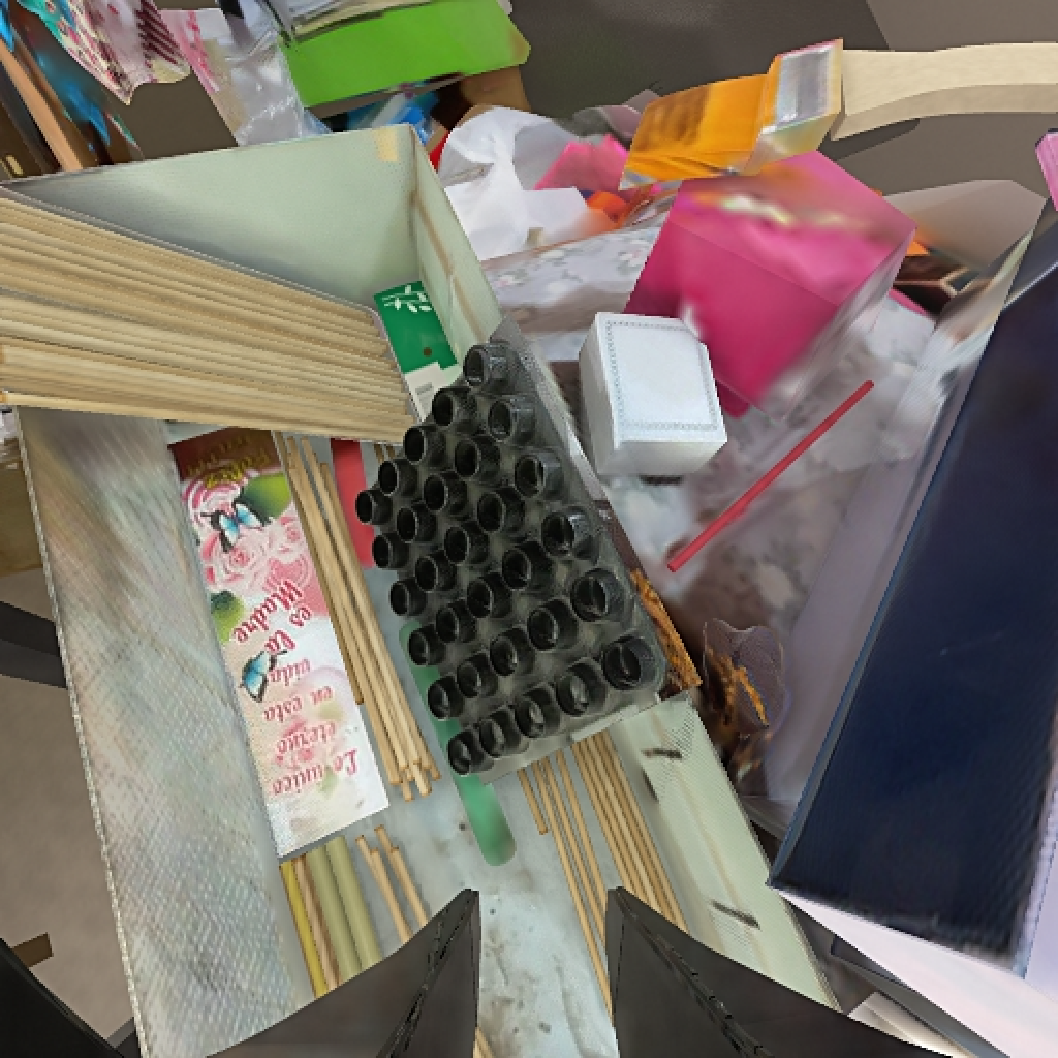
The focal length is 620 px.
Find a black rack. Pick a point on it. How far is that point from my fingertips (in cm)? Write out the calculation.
Where the fingertips would meet: at (541, 879), depth ~ 10.6 cm
Black rack: at (534, 587), depth ~ 20.2 cm
Ahead = object depth - fingertip depth = 20.2 - 10.6 = 9.6 cm
Right of the fingertips ~ 0.0 cm
Down from the fingertips ~ -4.1 cm
Distance = sqrt(ahead**2 + right**2 + down**2) = sqrt(9.6**2 + 0.0**2 + (-4.1)**2) = 10.4 cm
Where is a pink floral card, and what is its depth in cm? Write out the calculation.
Pixel: (294, 660)
Edge pixels: (222, 428), (333, 832)
Span in pixels = sqrt((333 - 222)**2 + (832 - 428)**2) = 419 px
True span ~ 18.2 cm
Depth = focal length * true span / span in pixels = 620 * 18.2 / 419 = 26.9 cm
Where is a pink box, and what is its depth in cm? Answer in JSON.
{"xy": [765, 244], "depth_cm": 22.0}
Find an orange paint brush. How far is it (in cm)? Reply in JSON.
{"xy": [728, 129], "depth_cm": 20.6}
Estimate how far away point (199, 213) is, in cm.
23.9
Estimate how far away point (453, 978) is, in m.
0.07
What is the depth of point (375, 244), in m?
0.28
